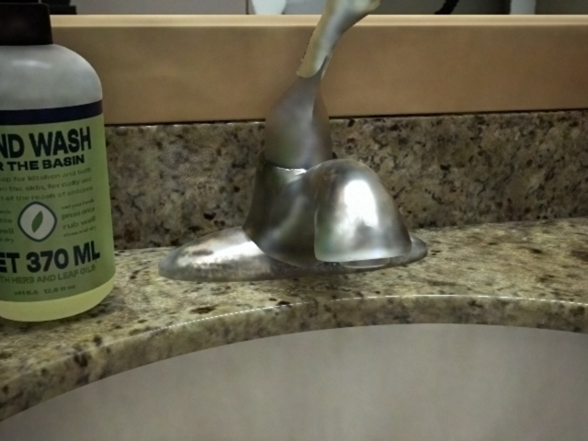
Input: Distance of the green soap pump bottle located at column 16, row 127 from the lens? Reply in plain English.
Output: Its depth is about 31.1 centimetres.
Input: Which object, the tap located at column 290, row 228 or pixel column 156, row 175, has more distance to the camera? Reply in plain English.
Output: I'd go with pixel column 156, row 175.
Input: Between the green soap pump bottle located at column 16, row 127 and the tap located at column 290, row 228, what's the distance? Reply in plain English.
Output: Approximately 13.9 centimetres.
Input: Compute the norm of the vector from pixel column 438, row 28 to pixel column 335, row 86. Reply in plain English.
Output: 7.7 centimetres
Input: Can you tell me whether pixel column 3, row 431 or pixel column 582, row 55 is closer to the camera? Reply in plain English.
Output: That's pixel column 3, row 431.
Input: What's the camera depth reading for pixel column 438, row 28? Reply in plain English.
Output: Roughly 45.5 centimetres.
